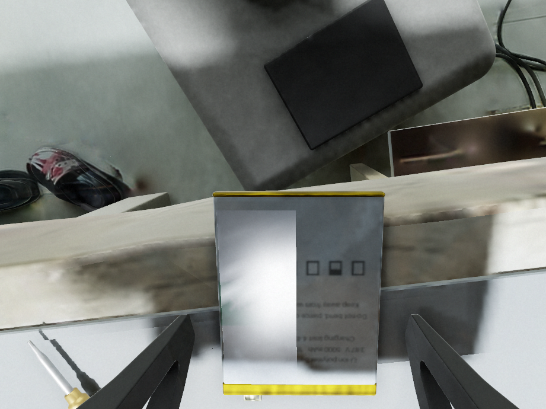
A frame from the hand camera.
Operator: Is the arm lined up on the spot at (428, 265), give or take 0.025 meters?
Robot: nope
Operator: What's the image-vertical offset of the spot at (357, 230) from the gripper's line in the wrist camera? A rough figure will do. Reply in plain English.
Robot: Around 0.03 meters up, I think.
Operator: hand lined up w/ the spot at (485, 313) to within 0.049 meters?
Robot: nope
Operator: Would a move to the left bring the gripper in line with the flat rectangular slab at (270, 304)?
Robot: yep
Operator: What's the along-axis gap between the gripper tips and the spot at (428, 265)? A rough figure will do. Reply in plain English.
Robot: Around 0.02 meters to go.
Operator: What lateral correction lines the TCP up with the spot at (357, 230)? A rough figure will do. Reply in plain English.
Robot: Roughly 0.02 meters to the right for the spot at (357, 230).
